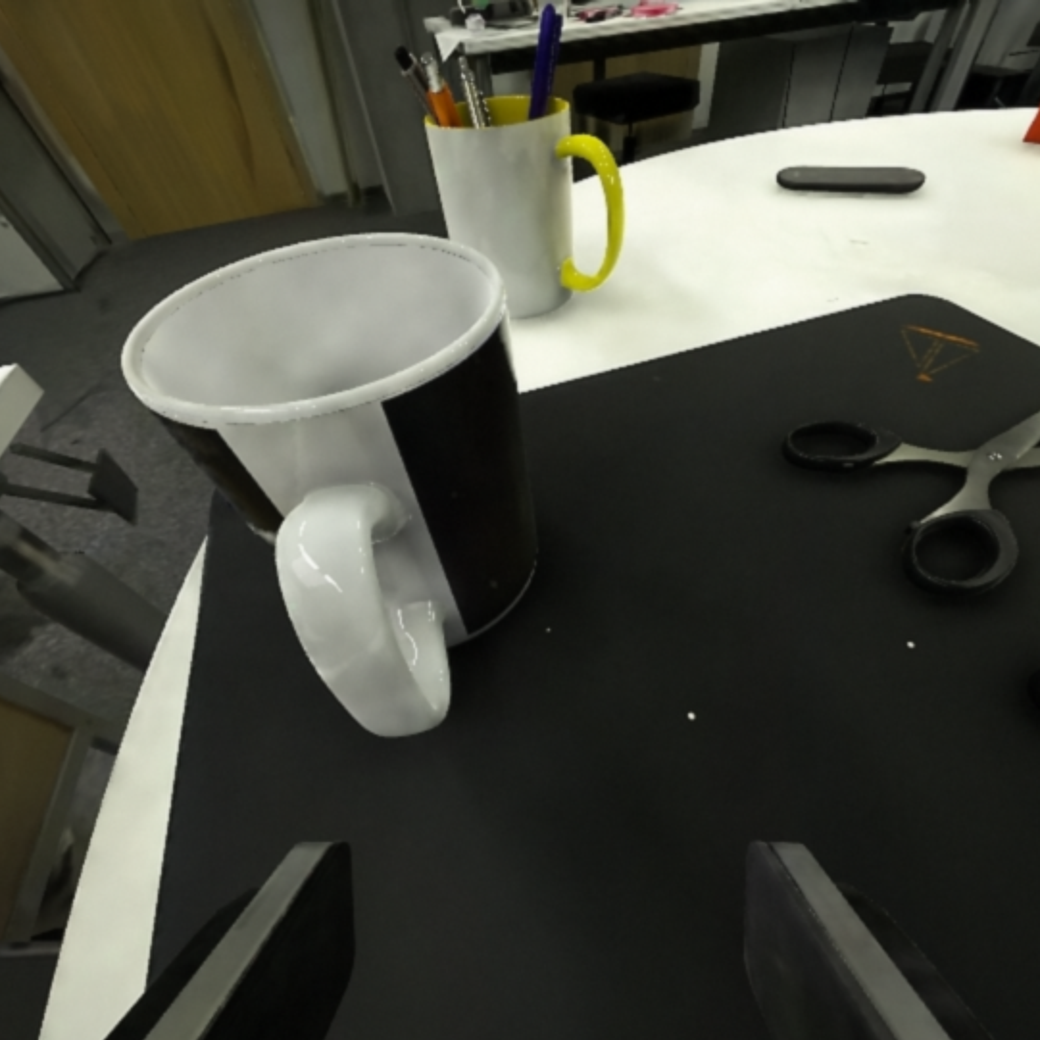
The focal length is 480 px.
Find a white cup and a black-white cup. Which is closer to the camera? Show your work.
White cup: pixel (512, 220), depth ≈ 27.3 cm
Black-white cup: pixel (329, 348), depth ≈ 16.0 cm
Comparison: 16.0 < 27.3
Closer to the camera: black-white cup
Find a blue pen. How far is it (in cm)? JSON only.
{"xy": [544, 37], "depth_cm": 25.9}
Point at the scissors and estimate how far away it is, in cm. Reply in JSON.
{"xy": [998, 543], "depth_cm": 17.2}
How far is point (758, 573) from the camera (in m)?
0.181
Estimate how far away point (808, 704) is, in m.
0.150
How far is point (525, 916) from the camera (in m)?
0.122
